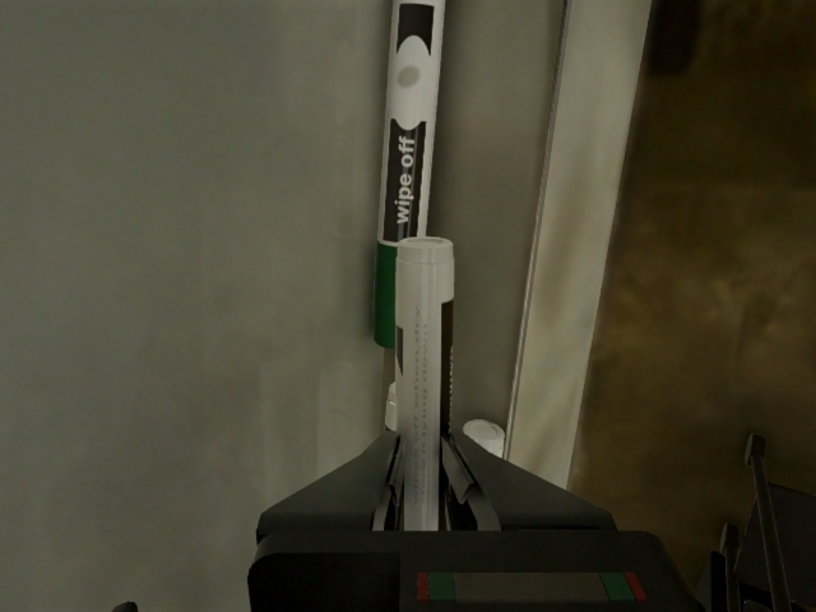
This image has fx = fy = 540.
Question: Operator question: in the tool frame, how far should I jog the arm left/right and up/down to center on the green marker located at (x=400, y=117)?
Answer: 0.7 centimeters left / 10.2 centimeters up.

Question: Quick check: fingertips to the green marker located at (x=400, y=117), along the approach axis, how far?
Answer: 3.7 centimeters.

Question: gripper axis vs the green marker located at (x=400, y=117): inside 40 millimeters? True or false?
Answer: False.

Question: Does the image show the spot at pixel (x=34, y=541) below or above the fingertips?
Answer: Below.

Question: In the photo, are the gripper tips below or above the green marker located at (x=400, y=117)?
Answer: Below.

